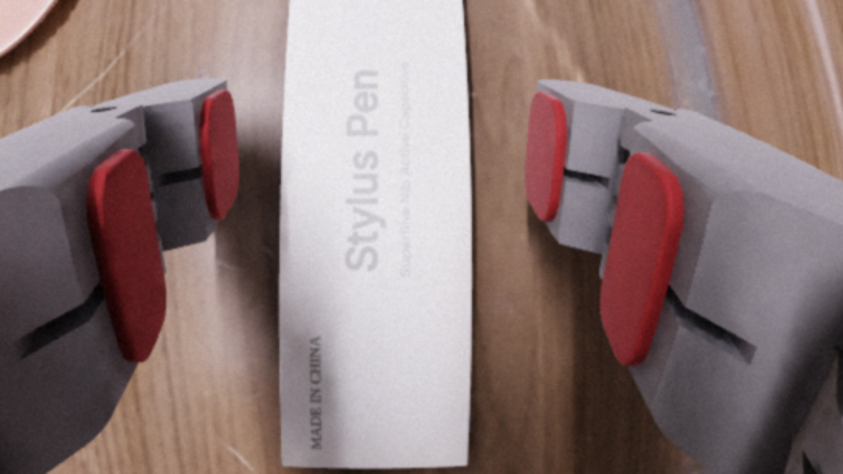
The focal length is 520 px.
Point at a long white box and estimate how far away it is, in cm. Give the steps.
Location: (392, 328)
Opposite edges: (281, 191), (471, 191)
Span in the image = 471 - 281 = 190 px
Physical span ~ 5.9 cm
Distance = focal length * physical span / span in the image = 520 * 5.9 / 190 = 16.1 cm
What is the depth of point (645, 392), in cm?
6.5
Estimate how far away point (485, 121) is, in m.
0.175
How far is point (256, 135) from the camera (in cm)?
17.5
